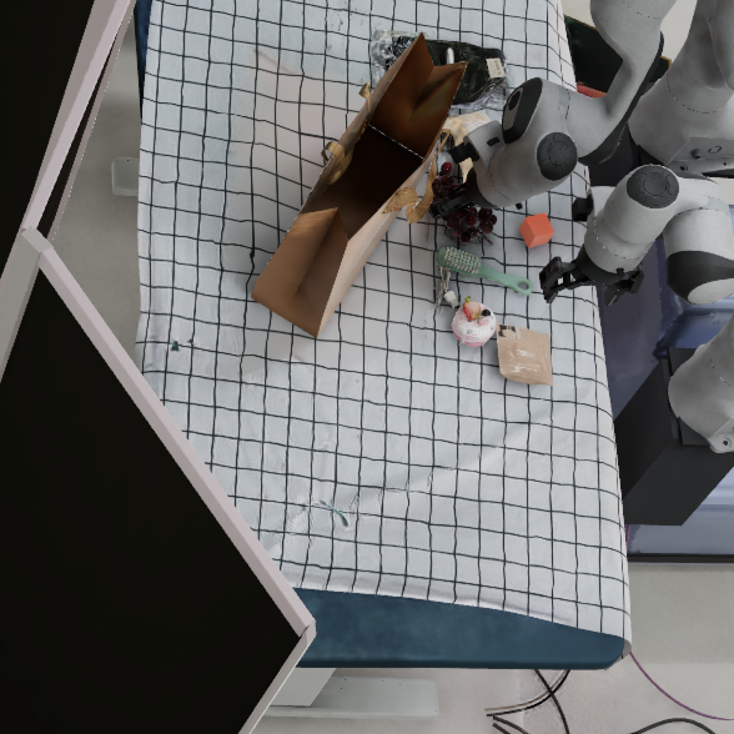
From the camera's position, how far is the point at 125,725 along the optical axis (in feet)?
11.73

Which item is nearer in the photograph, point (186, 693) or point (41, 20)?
point (186, 693)

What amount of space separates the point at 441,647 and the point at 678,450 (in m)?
0.57

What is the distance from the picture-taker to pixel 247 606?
3113mm

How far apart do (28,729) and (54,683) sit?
195 millimetres

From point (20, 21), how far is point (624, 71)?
903 millimetres

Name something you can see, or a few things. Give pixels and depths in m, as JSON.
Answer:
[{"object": "dark red grapes", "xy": [484, 215], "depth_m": 4.558}, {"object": "folding screen", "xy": [110, 632], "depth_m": 3.489}, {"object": "green brush", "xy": [461, 261], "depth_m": 4.529}, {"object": "brown paper bag", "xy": [323, 272], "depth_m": 4.295}]

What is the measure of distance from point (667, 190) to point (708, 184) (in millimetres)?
92

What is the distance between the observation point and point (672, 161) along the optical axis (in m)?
4.73

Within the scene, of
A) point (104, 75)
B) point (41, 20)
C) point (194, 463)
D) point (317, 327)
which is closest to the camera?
point (194, 463)

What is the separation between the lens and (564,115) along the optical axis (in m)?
4.31

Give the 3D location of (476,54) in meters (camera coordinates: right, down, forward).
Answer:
(0.179, -0.514, 4.708)

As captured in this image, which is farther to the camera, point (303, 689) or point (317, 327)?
point (303, 689)

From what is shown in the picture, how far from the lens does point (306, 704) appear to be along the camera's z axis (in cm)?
484.9

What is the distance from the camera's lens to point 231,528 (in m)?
3.06

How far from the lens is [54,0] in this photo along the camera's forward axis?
12.765 ft

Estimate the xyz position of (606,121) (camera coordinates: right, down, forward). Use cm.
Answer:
(36.2, -37.1, 434.0)

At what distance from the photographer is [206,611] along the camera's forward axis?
3209 mm
